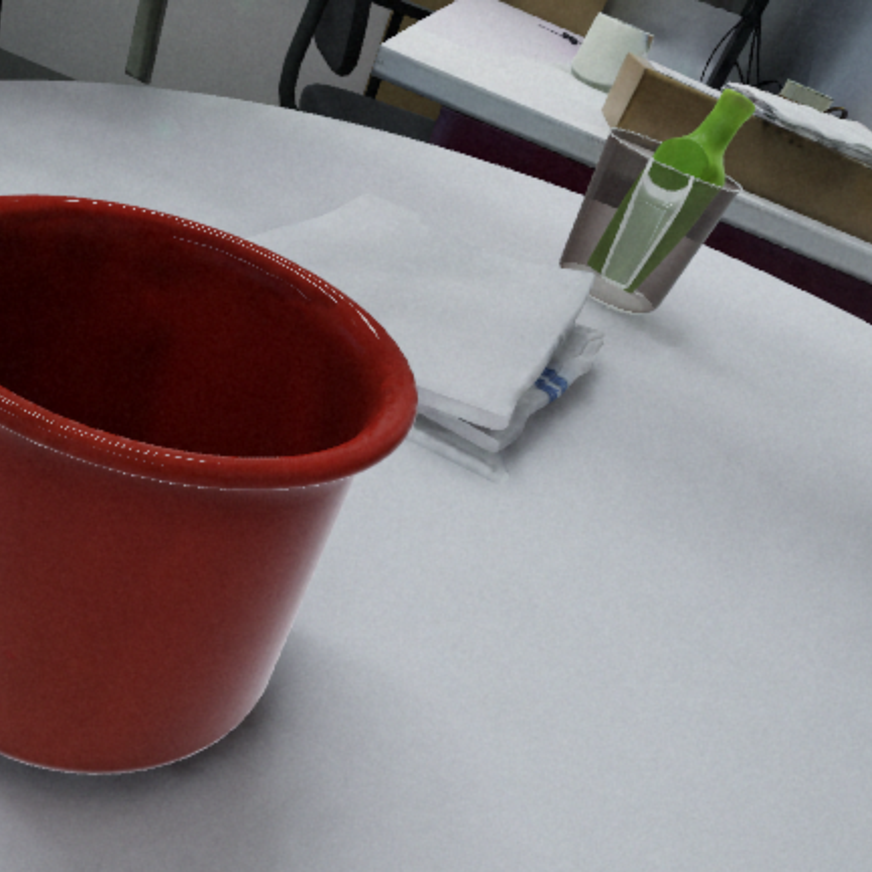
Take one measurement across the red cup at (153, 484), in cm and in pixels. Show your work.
Real span ≈ 11.1 cm
Edge pixels: (137, 205), (170, 762)
Span in pixels = √((170 − 137)² + (762 − 205)²) = 558 px
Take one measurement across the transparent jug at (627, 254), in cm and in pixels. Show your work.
Real span ≈ 8.3 cm
Edge pixels: (602, 304), (672, 167)
Span in pixels = √((672 − 602)² + (304 − 167)²) = 154 px
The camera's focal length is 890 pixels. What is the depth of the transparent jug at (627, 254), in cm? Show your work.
Distance = focal length × real span ÷ span in pixels = 890 × 8.3 ÷ 154 = 48.0 cm
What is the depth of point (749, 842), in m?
0.219
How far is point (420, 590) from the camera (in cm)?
25.3
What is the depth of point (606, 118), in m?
1.158
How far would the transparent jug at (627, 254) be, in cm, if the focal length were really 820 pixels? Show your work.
Distance = focal length × real span ÷ span in pixels = 820 × 8.3 ÷ 154 = 44.2 cm
